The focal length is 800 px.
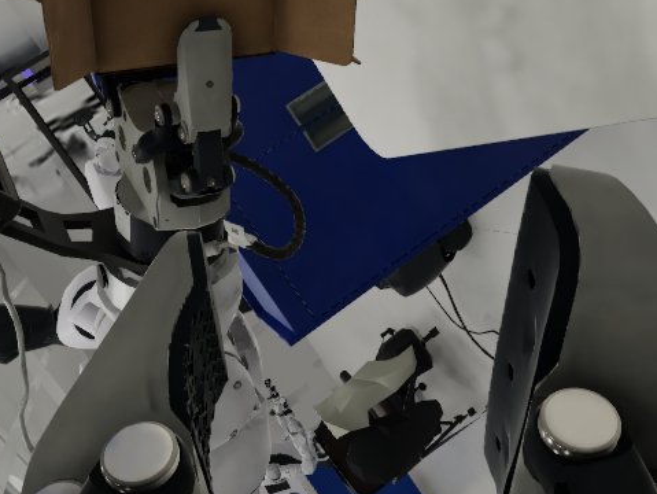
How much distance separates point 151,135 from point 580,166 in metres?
1.75

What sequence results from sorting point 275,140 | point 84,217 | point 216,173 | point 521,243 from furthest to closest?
point 275,140
point 84,217
point 216,173
point 521,243

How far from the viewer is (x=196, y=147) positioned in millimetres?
352

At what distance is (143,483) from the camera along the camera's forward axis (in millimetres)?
82

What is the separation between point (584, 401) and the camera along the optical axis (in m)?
0.08

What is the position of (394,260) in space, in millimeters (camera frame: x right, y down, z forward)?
(127, 25, 1548)

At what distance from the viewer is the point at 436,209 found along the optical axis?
61.57 inches

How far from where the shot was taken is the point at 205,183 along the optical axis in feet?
1.18

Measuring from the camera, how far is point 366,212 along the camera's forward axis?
5.024 feet

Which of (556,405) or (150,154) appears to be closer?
(556,405)

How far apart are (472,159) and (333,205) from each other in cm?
29.6

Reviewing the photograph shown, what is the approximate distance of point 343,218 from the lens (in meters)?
1.52

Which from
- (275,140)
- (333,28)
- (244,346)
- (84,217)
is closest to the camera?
(333,28)

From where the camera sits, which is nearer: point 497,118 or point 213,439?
point 213,439

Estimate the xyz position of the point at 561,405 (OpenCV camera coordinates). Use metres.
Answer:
(0.023, 0.016, 0.080)

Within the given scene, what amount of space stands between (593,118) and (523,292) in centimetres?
35.8

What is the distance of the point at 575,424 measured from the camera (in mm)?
78

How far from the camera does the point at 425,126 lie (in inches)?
25.41

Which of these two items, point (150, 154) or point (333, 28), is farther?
point (150, 154)

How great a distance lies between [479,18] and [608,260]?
0.41 metres

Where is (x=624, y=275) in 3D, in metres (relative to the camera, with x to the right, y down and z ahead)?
(0.032, 0.003, 0.084)

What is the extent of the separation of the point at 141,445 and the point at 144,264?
0.35 metres

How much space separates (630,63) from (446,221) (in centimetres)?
119.6
